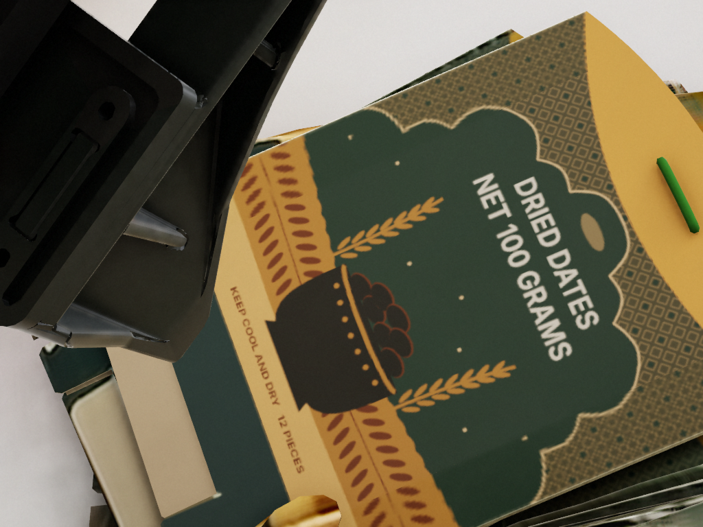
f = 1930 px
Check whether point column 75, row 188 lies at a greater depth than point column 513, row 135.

No.

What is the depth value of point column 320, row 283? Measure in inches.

Depth: 24.6 inches.

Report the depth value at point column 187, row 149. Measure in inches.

14.0 inches, roughly.

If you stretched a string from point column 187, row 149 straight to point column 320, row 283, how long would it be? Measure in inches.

Somewhere around 10.7 inches.

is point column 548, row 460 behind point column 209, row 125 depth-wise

Yes.

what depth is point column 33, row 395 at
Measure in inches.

26.5 inches, roughly.

